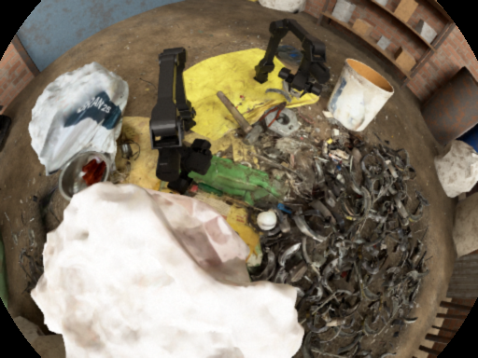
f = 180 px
- deeper of the grey plate at column 280, row 130 and the small white rounded knob at column 262, row 219: The grey plate
- the white plastic drum at column 360, row 82 or the bowl at column 68, row 184 in front: The bowl
- measured distance the grey plate at column 280, row 130 to the bowl at column 68, row 184: 940 millimetres
- point-to-point distance the white sack at column 65, row 123–the hammer at column 250, row 137: 775 millimetres
- 3D dist the white plastic drum at column 360, row 82 to the small white rounded knob at column 262, row 219: 774 millimetres
- required jaw opening for the small white rounded knob at column 262, row 219: 72 millimetres
